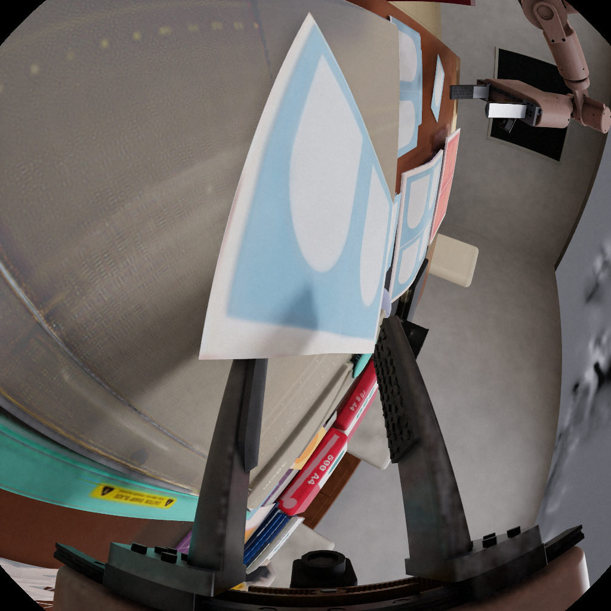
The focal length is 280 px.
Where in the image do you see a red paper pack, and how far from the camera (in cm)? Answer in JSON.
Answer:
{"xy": [332, 457], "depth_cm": 58.0}

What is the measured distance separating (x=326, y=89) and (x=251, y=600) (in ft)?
0.618

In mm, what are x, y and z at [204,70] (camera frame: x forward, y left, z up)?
(63, 33, 77)

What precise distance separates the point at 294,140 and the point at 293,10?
71 mm

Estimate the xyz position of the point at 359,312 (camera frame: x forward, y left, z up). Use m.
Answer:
(0.190, -0.038, -0.005)

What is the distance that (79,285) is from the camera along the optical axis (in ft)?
0.202

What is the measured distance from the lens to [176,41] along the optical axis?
0.050 metres

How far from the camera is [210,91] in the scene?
0.227 feet

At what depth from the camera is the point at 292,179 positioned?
90mm

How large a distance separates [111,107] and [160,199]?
3.4cm

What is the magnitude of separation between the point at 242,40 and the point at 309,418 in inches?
12.10

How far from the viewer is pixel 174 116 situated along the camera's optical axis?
6.5cm

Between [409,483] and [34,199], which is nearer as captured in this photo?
[34,199]

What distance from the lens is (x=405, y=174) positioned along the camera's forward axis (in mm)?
371

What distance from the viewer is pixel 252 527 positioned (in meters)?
0.433

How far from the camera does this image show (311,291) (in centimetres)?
11.6

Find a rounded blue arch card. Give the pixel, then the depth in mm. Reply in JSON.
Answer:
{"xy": [440, 69], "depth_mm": 381}

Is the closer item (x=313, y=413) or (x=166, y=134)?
(x=166, y=134)

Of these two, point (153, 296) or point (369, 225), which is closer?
point (153, 296)
